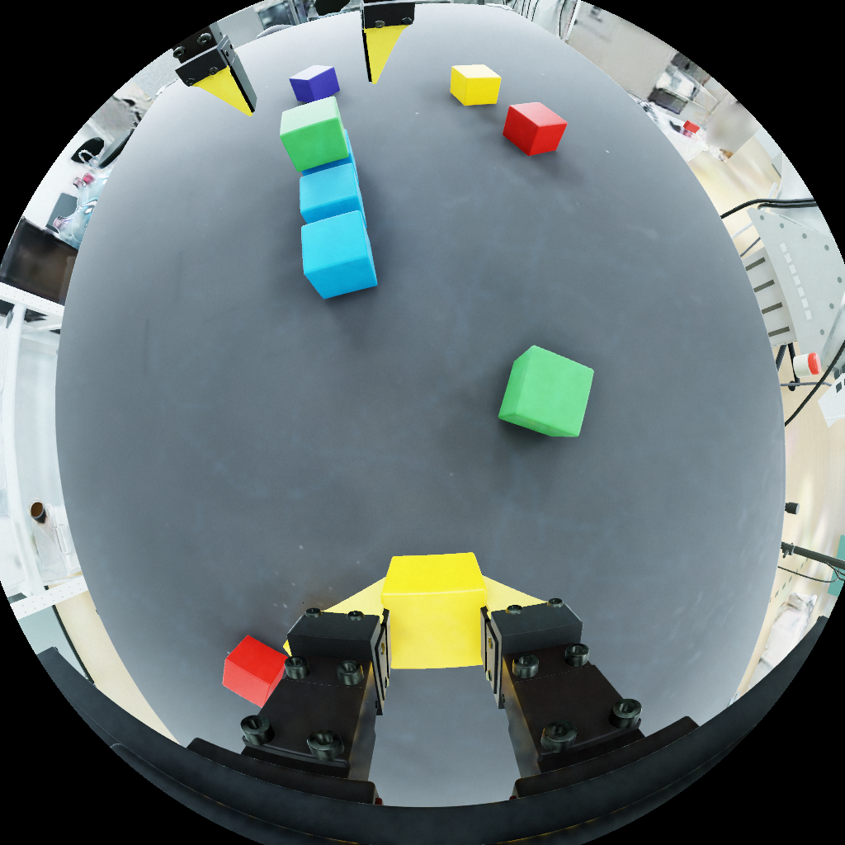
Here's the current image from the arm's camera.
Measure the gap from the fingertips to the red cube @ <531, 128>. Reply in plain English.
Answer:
I estimate 10.4 in.
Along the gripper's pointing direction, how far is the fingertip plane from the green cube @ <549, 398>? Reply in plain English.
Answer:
Estimated 0.6 in.
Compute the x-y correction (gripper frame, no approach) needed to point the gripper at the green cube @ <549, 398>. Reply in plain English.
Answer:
It's 1.8 in right and 2.9 in up.
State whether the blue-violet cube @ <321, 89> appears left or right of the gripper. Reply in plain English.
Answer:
My answer: left.
